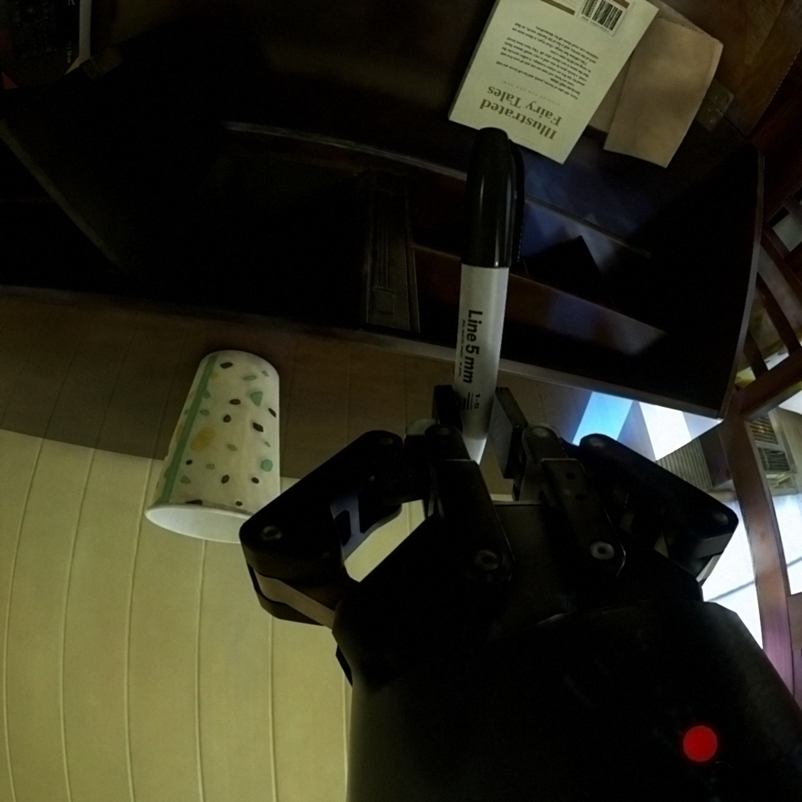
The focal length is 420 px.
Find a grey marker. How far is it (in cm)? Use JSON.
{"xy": [475, 328], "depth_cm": 14.7}
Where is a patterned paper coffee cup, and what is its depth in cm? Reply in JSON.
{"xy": [236, 406], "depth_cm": 23.5}
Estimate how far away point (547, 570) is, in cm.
8.0
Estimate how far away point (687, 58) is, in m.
0.239
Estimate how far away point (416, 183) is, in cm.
41.4
